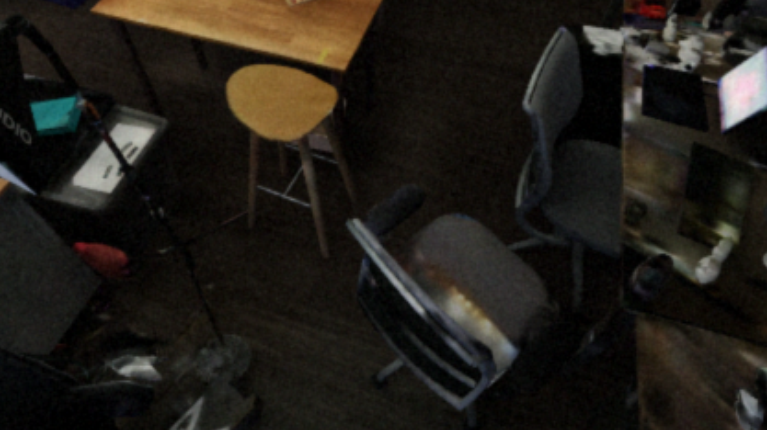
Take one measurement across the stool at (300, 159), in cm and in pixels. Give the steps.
Actual span ≈ 39.9 cm
Edges: (250, 168), (342, 152)
Span in the image = √((342 − 250)² + (168 − 152)²) = 93 px
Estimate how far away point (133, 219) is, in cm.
224.6
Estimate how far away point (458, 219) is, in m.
1.837
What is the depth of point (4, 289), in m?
1.645
